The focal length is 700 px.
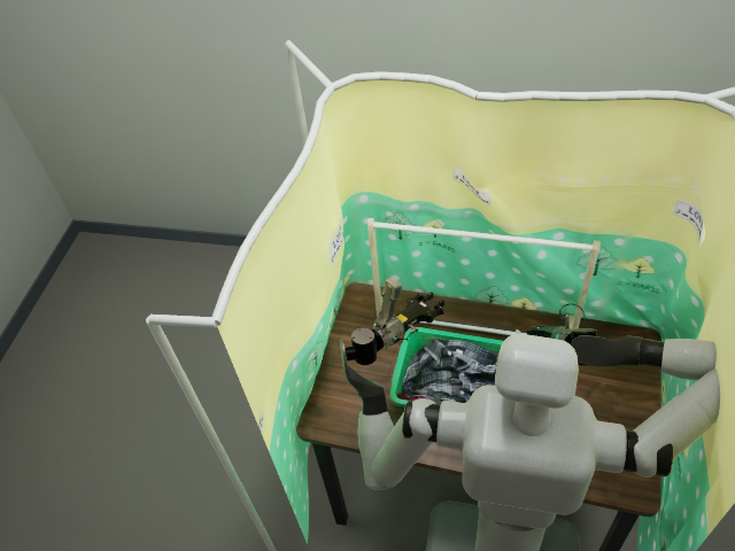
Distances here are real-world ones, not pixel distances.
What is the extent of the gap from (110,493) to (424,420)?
5.914ft

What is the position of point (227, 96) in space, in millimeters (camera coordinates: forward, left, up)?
(2876, 574, 734)

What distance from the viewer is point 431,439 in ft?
5.007

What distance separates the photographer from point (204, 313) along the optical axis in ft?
10.945

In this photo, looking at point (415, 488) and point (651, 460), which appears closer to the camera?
point (651, 460)

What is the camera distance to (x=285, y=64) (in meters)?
2.702

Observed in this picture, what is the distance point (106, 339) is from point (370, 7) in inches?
76.36

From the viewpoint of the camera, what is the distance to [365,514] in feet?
8.714

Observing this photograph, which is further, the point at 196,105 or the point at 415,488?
the point at 196,105

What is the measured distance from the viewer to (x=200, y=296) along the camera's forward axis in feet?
11.178

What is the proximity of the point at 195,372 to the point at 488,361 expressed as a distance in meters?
1.561

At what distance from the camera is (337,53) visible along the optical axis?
2.620 meters

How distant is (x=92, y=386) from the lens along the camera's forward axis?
3120 millimetres

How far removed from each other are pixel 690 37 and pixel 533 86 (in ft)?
1.704

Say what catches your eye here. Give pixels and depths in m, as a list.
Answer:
- clothing rack (575,320): 2.076 m

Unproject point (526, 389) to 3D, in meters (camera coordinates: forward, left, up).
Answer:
(1.332, -0.297, -0.214)

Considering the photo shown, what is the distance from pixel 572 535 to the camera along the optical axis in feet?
7.522

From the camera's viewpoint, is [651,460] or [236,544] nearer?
[651,460]
